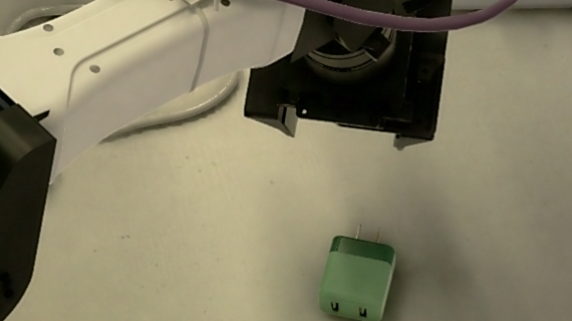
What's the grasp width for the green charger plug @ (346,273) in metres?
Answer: 0.04 m
